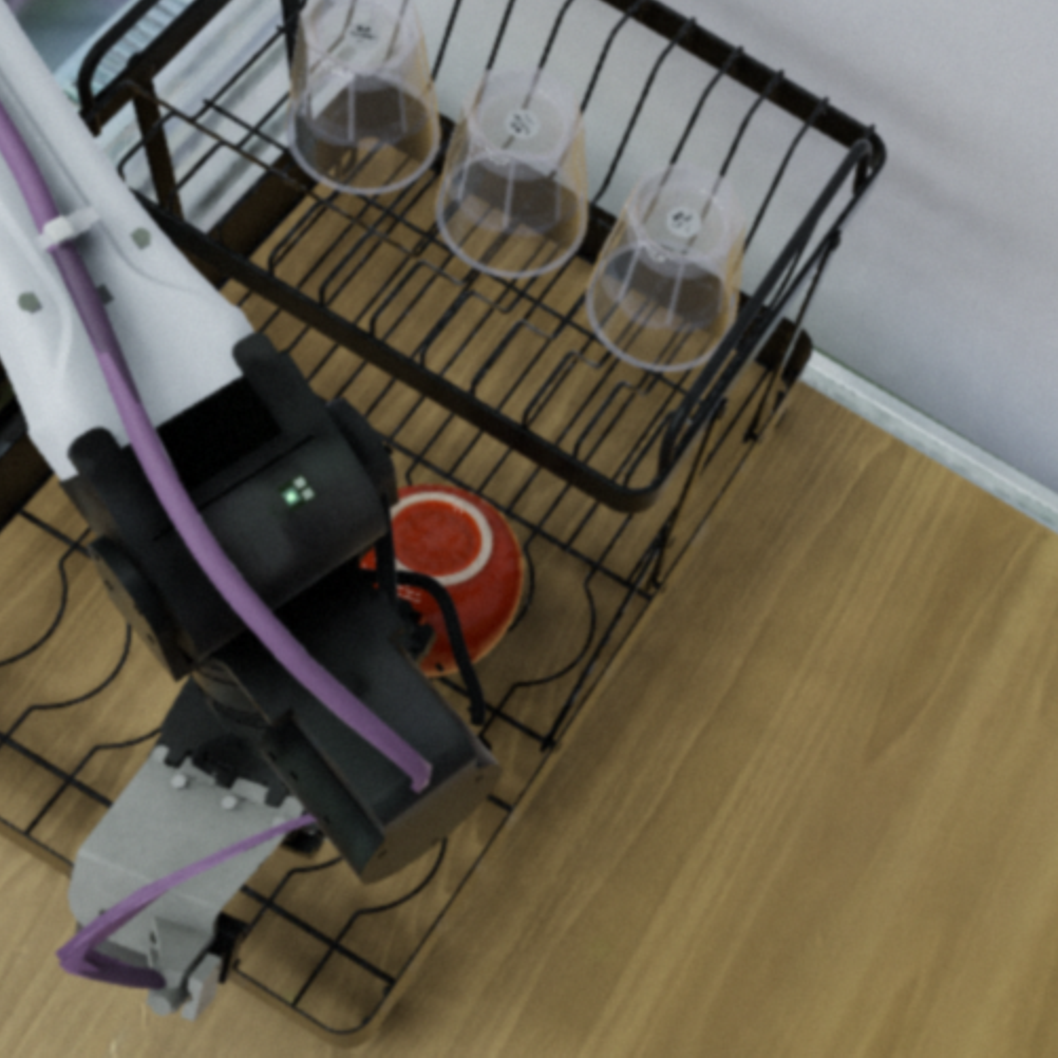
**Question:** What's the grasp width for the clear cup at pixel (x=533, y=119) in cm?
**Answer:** 5.9

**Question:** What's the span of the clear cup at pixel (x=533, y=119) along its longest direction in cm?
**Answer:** 8.9

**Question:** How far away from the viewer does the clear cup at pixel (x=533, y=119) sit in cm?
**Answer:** 68.3

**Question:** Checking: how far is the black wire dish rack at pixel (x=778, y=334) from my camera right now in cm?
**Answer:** 91.0

